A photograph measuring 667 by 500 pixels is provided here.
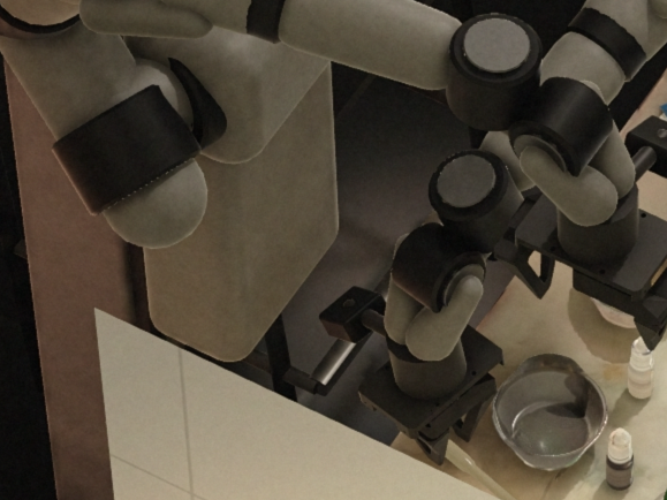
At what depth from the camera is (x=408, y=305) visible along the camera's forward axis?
4.30 m

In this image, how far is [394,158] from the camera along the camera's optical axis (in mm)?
5645

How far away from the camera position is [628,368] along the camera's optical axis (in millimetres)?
4448

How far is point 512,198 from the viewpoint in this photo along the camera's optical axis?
425.6cm

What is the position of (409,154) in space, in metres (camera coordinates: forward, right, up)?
(5.647, 0.077, 0.096)

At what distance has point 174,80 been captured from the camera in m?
4.16

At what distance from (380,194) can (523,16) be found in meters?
0.27

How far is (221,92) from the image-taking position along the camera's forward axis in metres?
4.15

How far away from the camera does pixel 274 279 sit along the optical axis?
4440mm

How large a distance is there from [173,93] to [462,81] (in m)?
0.40

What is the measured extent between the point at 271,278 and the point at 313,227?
6.5 cm

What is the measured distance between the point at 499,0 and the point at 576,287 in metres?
1.88

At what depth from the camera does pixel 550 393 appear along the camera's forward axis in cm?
446.3

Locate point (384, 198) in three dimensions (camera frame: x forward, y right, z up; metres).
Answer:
(5.614, 0.051, 0.051)

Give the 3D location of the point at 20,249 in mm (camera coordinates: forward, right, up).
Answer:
(5309, -297, 1)

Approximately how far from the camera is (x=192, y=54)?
4.14 m
